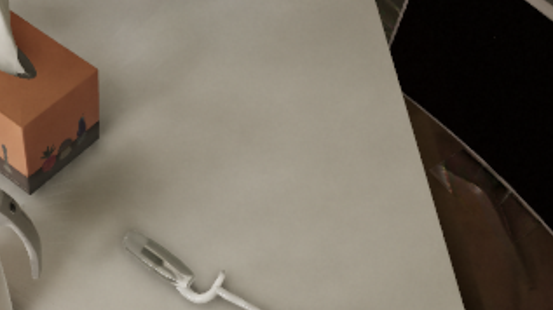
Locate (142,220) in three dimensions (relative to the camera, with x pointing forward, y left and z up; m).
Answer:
(0.927, 0.153, -0.075)

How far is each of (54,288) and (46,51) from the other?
0.853 ft

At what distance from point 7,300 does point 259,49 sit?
1.658ft

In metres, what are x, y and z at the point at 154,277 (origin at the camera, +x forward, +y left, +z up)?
(0.884, 0.133, -0.134)

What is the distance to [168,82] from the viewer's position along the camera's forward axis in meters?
1.064

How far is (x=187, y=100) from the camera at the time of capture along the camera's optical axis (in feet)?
3.448

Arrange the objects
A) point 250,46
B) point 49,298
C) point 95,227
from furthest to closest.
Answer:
point 250,46 → point 95,227 → point 49,298

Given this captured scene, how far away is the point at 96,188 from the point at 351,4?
0.492 m

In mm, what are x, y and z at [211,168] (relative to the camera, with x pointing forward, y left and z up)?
(990, 78, -16)

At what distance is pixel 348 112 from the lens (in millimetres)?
1083

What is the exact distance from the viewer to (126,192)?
3.108ft

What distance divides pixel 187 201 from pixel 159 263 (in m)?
0.102

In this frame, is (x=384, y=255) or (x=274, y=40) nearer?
(x=384, y=255)

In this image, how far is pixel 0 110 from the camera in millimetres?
839

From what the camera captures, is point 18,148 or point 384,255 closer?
point 18,148

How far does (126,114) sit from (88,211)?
15.4cm

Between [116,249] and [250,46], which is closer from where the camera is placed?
[116,249]

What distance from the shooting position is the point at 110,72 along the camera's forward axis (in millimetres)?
1059

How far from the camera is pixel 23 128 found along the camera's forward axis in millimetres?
832

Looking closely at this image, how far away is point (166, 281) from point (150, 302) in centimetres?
3.1

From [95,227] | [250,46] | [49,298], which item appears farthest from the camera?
[250,46]

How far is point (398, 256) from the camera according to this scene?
95.5cm

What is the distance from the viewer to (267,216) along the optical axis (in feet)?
3.147
